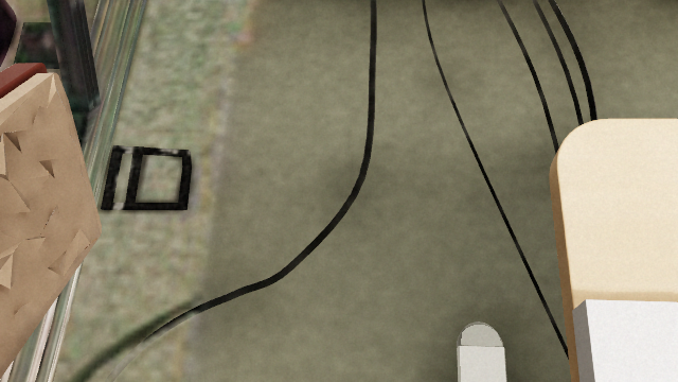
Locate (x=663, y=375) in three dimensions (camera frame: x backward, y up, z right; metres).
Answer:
(-0.233, -0.071, 0.125)

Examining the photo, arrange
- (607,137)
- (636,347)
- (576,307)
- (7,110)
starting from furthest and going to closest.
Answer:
(607,137)
(576,307)
(636,347)
(7,110)

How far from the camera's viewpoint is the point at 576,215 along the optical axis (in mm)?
283

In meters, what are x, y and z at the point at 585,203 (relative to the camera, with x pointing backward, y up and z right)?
(-0.286, -0.006, 0.116)

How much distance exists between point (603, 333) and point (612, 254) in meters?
0.048

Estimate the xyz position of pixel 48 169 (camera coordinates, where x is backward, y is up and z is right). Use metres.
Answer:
(-0.067, 0.002, -0.032)

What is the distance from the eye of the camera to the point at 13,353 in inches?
2.39

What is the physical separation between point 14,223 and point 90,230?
0.016 metres

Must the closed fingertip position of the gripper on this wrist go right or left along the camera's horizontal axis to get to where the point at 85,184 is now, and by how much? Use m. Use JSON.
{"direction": "left", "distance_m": 0.038}

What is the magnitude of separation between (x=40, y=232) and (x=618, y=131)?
0.291 meters

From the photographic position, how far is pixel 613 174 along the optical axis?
0.290 meters

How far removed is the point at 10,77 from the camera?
0.066 metres

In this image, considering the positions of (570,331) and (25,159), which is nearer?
(25,159)

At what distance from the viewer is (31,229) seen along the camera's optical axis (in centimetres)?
6.4

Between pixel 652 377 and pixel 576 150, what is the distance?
0.112 m

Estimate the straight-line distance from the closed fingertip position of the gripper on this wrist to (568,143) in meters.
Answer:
0.251

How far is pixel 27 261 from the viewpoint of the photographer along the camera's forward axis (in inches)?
2.48

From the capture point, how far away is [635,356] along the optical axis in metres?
0.237

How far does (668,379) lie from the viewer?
232 mm

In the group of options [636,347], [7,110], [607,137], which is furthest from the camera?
[607,137]

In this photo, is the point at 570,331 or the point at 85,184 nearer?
the point at 85,184

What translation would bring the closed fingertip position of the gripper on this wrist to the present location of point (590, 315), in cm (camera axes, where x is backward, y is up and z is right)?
(-17.2, -5.4, 9.5)

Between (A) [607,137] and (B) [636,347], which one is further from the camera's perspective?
(A) [607,137]

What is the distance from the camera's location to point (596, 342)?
240mm

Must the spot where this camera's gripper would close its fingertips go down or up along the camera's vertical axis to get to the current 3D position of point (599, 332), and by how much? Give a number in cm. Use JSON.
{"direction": "down", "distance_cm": 6.1}

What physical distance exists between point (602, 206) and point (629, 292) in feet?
0.136
